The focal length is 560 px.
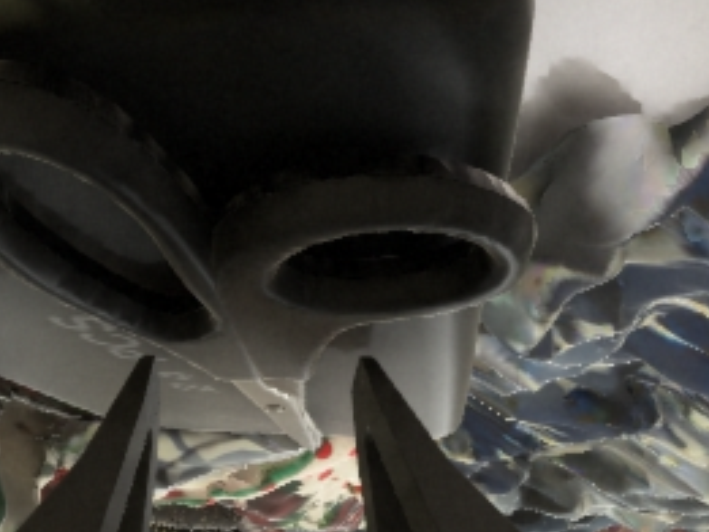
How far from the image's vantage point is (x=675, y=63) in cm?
12.1

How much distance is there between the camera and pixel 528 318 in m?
0.157

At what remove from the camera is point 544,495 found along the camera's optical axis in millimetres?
390

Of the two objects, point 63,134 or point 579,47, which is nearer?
point 63,134

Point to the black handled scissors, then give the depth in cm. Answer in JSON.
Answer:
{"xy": [243, 289], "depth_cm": 7.7}

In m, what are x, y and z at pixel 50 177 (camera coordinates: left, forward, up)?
(0.042, 0.070, 0.012)

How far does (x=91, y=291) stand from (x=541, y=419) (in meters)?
0.260

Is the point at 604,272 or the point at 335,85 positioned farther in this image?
the point at 604,272

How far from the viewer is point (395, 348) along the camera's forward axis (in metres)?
0.131

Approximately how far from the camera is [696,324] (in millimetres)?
212

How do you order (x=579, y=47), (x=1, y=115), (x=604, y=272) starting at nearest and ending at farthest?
1. (x=1, y=115)
2. (x=579, y=47)
3. (x=604, y=272)

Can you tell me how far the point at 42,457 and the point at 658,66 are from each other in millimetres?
234

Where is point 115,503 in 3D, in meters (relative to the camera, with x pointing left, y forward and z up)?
(0.038, 0.083, -0.038)

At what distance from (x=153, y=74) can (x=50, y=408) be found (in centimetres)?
19.4

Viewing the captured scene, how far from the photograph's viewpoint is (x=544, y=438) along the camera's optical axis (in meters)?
0.307

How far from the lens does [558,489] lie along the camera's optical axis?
38.6 cm

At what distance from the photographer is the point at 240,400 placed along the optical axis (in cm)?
18.7

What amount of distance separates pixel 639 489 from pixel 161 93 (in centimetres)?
36.3
